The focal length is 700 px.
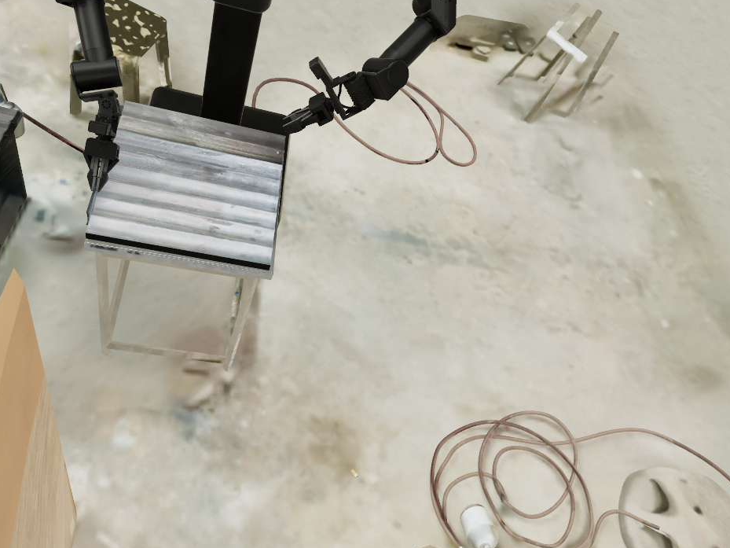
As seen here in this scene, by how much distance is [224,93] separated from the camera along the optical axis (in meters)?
2.496

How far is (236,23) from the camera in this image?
2.247 m

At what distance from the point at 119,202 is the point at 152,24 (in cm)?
113.3

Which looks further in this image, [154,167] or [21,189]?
[21,189]

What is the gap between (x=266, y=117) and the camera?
9.542ft

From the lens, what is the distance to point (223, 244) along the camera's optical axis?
1.932m

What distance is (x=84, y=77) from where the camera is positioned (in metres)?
1.815

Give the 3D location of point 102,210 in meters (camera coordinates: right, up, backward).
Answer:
(-0.704, 0.171, -1.884)

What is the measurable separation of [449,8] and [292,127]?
0.529m

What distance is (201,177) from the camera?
203.1cm

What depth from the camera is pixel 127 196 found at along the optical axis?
192.7cm

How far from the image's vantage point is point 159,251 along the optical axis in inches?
74.38

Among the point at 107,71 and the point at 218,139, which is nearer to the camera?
the point at 107,71

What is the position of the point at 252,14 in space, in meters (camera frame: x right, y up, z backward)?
(-0.354, 0.818, -2.215)

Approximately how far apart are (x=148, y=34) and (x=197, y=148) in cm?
88.9

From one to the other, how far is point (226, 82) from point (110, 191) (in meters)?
0.725

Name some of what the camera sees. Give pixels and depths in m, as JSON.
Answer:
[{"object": "white cylinder", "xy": [488, 535], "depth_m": 2.315}, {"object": "beige frame stand", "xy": [101, 260], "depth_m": 1.923}, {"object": "grey corrugated panel", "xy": [172, 174], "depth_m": 2.004}]

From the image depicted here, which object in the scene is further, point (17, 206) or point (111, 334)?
point (17, 206)
